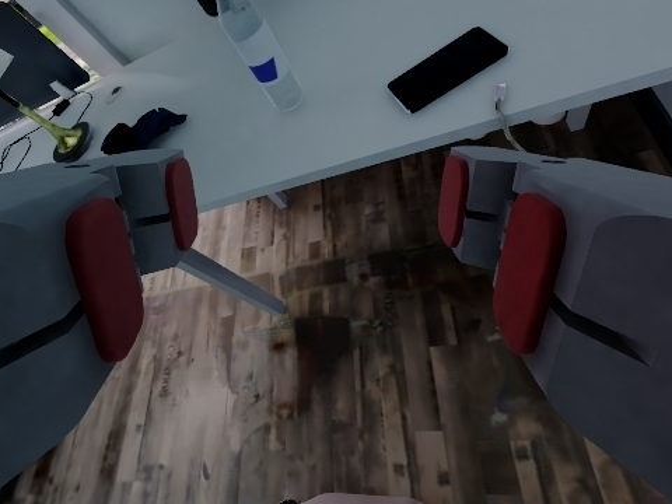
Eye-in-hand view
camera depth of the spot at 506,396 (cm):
96
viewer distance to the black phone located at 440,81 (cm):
51
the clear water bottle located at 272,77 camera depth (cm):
56
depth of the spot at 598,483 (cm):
83
